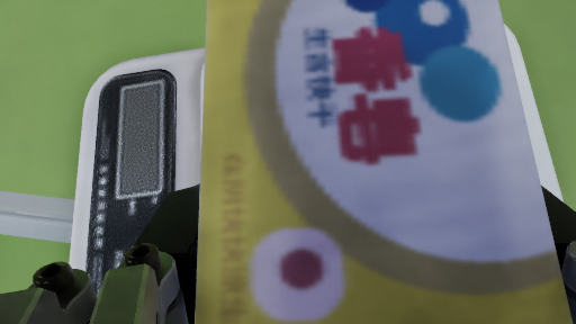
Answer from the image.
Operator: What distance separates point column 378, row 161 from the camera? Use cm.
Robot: Approx. 7.1 cm
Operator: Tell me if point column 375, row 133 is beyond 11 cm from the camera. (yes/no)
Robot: No
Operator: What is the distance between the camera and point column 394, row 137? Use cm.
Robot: Approx. 7.2 cm
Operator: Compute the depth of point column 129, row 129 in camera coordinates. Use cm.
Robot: Approx. 18.1 cm
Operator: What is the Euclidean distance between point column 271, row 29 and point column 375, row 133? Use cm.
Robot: Approx. 2.9 cm
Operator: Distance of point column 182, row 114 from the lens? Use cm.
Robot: Approx. 18.2 cm
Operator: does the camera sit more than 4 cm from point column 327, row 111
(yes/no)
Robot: Yes
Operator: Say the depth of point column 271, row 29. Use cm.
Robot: Approx. 8.1 cm
